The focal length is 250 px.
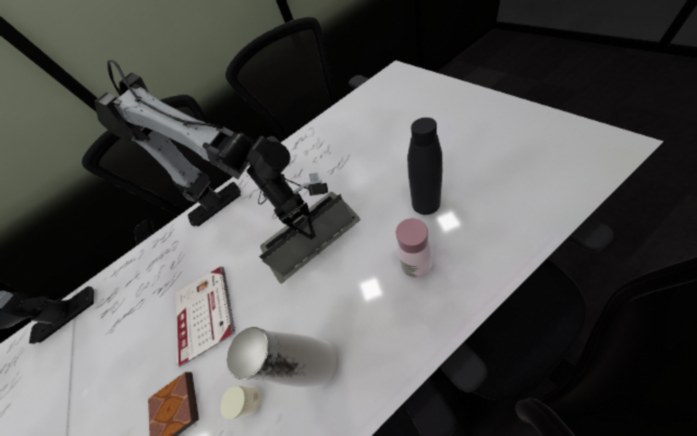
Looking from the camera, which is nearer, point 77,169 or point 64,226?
point 77,169

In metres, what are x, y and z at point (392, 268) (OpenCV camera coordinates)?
(0.106, 0.121, 0.591)

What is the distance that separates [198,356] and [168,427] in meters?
0.133

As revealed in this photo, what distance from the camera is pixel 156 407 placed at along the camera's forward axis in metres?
0.546

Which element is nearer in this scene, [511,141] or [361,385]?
[361,385]

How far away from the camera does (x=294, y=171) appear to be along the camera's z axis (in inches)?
34.54

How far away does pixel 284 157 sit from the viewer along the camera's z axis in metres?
0.487

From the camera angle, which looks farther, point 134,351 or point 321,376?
point 134,351

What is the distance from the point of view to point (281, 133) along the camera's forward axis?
1.260 metres

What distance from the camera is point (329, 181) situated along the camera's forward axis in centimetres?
80.4

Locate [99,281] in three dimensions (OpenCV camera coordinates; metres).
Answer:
(-0.856, 0.219, 0.848)

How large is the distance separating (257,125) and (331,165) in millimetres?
981

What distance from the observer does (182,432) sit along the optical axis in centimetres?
52.6

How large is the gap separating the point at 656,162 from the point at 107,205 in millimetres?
2911

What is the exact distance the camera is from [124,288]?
2.622ft

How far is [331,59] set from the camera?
160.3cm

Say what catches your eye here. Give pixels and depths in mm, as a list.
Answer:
- brown patterned box [163,410]: 538 mm
- black bottle [428,179]: 524 mm
- chair [295,65]: 1200 mm
- gray thermos bottle [320,361]: 430 mm
- cream container [242,401]: 466 mm

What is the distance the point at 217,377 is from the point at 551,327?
2.798 ft
